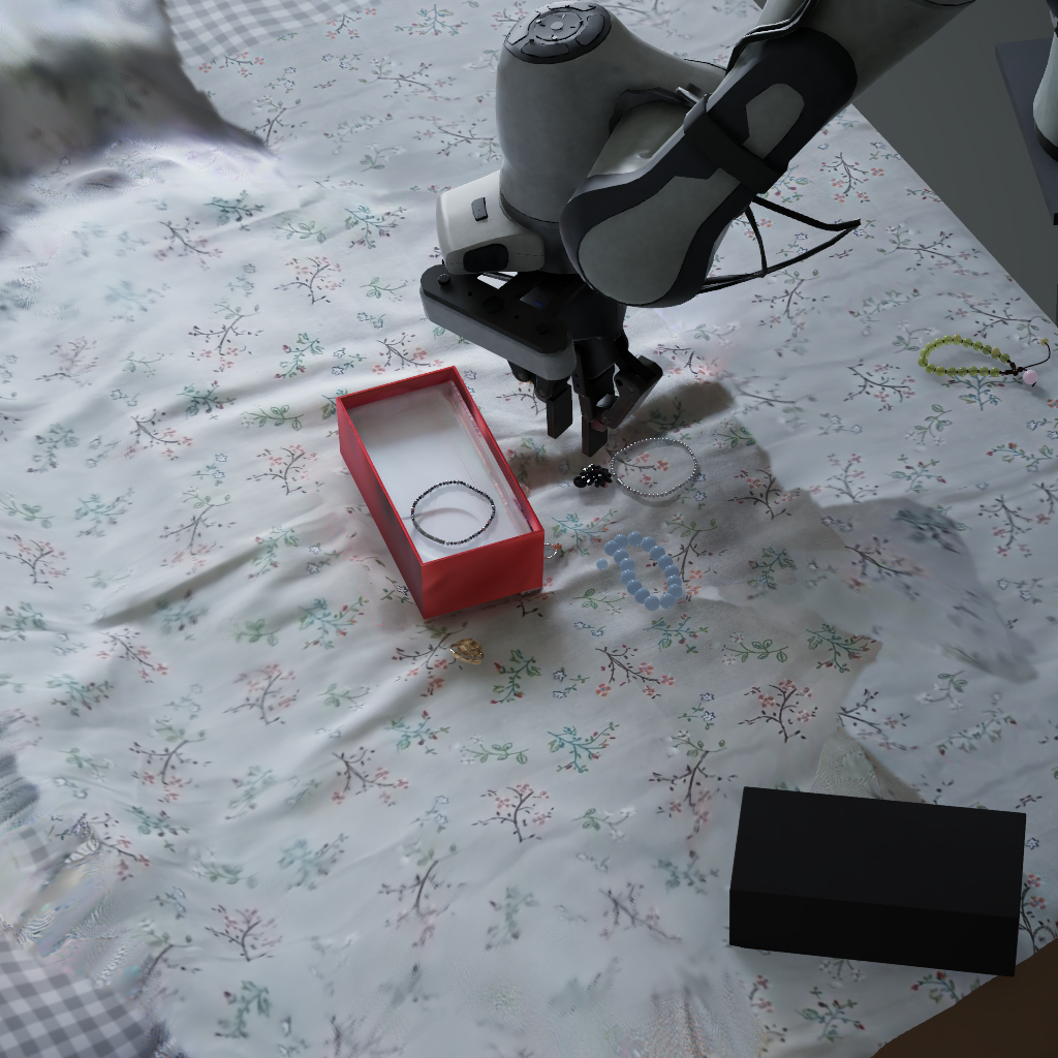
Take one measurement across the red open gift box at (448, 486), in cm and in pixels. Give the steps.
True size ≈ 10.6 cm
Opposite edges: (376, 523), (505, 458)
Size in the image = √((505 − 376)² + (523 − 458)²) = 144 px
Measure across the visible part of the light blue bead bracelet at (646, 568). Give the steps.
True size ≈ 3.8 cm
Opposite edges: (624, 584), (667, 555)
Size in the image = √((667 − 624)² + (584 − 555)²) = 52 px
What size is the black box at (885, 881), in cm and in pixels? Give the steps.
True size ≈ 18.5 cm
Opposite edges: (732, 867), (1020, 895)
Size in the image = √((1020 − 732)² + (895 − 867)²) = 289 px
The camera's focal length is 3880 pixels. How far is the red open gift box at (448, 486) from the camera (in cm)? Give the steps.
Depth = focal length × true size / size in the image = 3880 × 10.6 / 144 = 285.6 cm
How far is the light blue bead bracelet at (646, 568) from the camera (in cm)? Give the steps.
Depth = focal length × true size / size in the image = 3880 × 3.8 / 52 = 283.5 cm
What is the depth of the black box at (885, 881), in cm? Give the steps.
Depth = focal length × true size / size in the image = 3880 × 18.5 / 289 = 248.4 cm
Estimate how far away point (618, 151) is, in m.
2.460
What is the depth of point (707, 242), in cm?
242.1
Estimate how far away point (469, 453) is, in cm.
282.1
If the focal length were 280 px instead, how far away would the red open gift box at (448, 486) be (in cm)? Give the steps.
Depth = focal length × true size / size in the image = 280 × 10.6 / 144 = 20.6 cm
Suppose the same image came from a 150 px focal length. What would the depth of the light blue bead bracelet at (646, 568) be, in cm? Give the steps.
Depth = focal length × true size / size in the image = 150 × 3.8 / 52 = 11.0 cm
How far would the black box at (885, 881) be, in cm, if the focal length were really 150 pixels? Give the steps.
Depth = focal length × true size / size in the image = 150 × 18.5 / 289 = 9.6 cm
